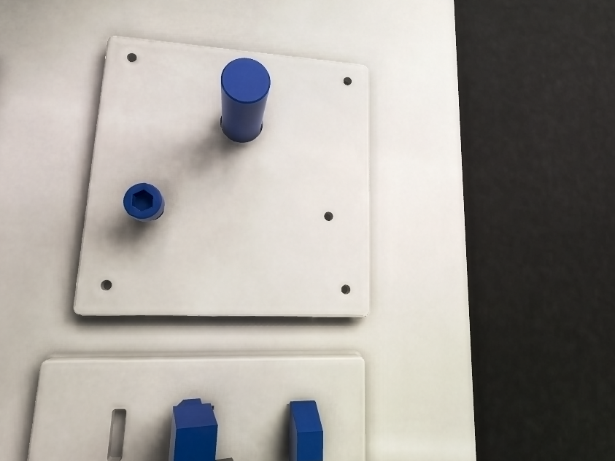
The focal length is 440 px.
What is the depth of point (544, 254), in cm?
21.4
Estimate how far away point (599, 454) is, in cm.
20.0
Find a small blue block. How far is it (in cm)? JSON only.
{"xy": [198, 440], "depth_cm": 13.0}
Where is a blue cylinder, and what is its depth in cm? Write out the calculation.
Position in the image: (246, 83)
Opposite edges: (221, 100), (266, 100)
Span in the image = 266 - 221 = 45 px
True span: about 1.6 cm
Distance from the camera = focal length * true span / span in the image = 440 * 1.6 / 45 = 15.6 cm
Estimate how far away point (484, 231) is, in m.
0.211
